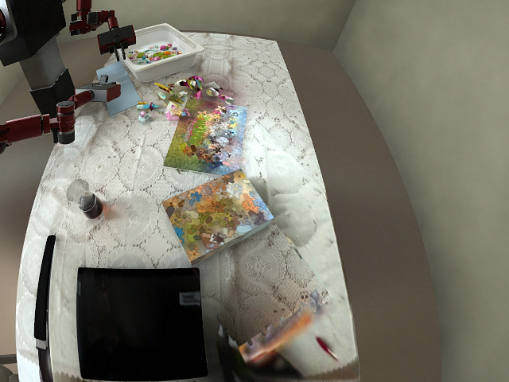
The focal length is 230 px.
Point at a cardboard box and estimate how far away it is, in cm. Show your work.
Position in the image: (211, 207)
Edges: (175, 234), (257, 193)
Span in pixels = sqrt((257 - 175)^2 + (234 - 193)^2) = 92 px
True span: about 21.5 cm
Depth = focal length * true span / span in pixels = 230 * 21.5 / 92 = 53.8 cm
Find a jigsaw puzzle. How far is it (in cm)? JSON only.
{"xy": [196, 149], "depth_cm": 64.8}
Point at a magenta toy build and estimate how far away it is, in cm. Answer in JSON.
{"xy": [184, 82], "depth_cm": 73.6}
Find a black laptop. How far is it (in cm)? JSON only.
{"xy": [152, 329], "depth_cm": 38.3}
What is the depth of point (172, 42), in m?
0.934
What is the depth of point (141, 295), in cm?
41.4
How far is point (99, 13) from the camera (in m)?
0.575
